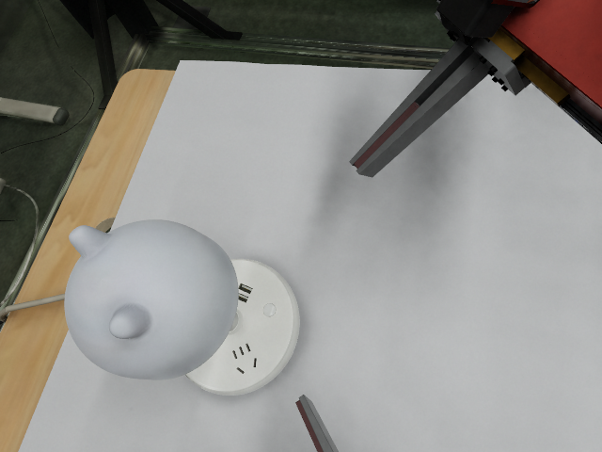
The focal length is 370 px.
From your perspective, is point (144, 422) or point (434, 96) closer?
point (434, 96)

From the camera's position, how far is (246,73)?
468 millimetres

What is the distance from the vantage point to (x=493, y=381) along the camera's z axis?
0.301m

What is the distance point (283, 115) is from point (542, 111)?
27.8 centimetres

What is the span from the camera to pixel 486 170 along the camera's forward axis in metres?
0.369

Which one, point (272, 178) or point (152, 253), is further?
point (272, 178)

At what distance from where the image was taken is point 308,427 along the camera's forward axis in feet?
0.683

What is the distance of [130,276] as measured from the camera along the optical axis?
0.165 metres

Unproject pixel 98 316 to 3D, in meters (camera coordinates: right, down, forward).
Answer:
(-0.090, 0.040, 0.163)

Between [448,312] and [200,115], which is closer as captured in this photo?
[448,312]

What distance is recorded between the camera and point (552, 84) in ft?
0.604

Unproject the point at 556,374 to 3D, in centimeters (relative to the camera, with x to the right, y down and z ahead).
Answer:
(20.6, 11.9, 29.5)

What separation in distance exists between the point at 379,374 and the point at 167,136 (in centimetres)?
35.8

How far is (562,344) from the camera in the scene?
302 millimetres

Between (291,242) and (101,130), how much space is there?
12.89 inches

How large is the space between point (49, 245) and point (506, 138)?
0.534 meters

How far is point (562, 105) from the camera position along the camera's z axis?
0.190m
